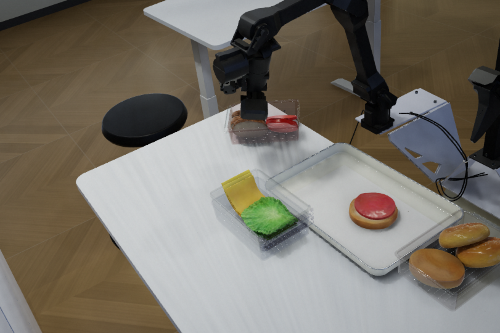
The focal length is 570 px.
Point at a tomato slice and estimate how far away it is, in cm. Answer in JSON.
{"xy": [386, 206], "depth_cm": 119.6}
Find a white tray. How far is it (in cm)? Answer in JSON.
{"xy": [409, 192], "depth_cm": 126.2}
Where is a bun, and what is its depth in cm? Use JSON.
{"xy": [381, 222], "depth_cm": 117.0}
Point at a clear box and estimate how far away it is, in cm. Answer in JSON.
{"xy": [296, 210], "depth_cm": 121.3}
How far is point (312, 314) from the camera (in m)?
1.038
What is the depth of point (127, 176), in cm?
148.4
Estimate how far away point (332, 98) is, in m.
3.230
